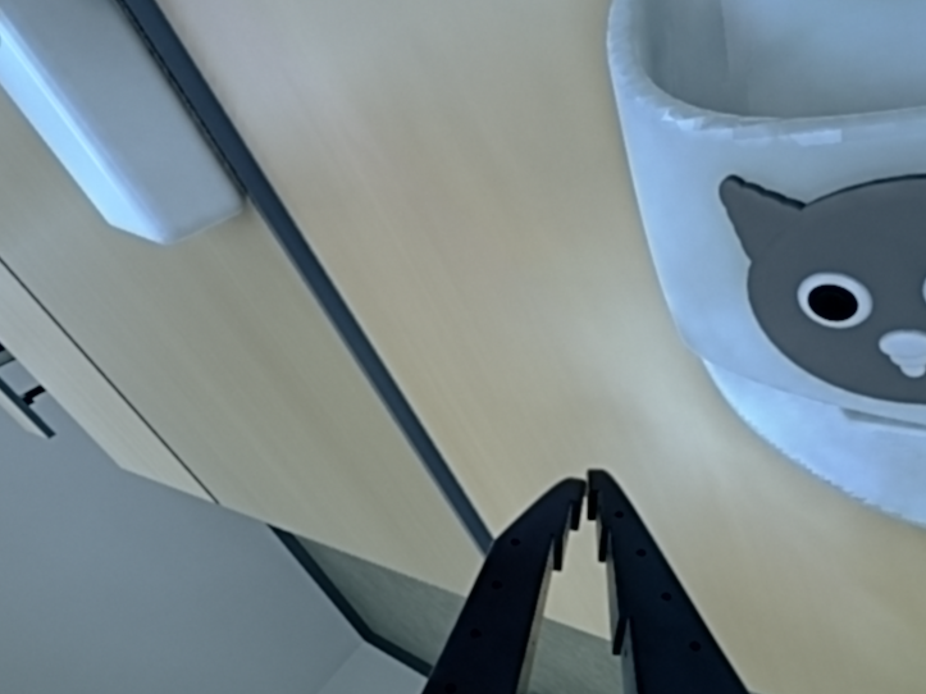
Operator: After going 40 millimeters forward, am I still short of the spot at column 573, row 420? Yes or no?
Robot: Yes.
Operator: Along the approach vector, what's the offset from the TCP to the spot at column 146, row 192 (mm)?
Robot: Roughly 135 millimeters.
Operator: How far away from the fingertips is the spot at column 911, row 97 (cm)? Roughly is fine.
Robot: Roughly 10 centimeters.
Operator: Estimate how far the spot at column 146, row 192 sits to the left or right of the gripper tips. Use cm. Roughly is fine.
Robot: Left 15 centimeters.
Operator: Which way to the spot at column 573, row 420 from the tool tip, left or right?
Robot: Right.
